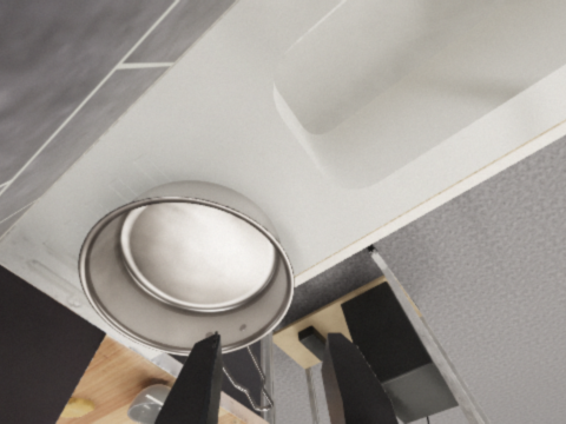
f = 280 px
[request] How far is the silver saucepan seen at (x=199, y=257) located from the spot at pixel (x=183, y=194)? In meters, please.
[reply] The vector from the silver saucepan seen at (x=199, y=257) to the spot at pixel (x=183, y=194) has a length of 0.051 meters.
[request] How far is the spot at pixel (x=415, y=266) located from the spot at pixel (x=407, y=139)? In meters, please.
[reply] The vector from the spot at pixel (x=415, y=266) to the spot at pixel (x=407, y=139) has a length of 0.918 meters.
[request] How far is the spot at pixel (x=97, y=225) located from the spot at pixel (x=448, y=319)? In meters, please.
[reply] The vector from the spot at pixel (x=97, y=225) to the spot at pixel (x=448, y=319) has a length of 1.269 meters.
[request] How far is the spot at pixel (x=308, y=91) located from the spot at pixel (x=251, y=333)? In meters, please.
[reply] The vector from the spot at pixel (x=308, y=91) to the spot at pixel (x=251, y=333) has a length of 0.170 meters.
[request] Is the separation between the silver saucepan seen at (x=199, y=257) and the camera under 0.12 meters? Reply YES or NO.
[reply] NO
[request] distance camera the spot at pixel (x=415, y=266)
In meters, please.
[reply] The spot at pixel (x=415, y=266) appears at a camera distance of 0.964 meters.
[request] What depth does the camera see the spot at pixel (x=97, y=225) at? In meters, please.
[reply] From the viewpoint of this photo, the spot at pixel (x=97, y=225) is 0.108 meters away.
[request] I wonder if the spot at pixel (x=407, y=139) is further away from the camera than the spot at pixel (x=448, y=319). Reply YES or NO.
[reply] NO
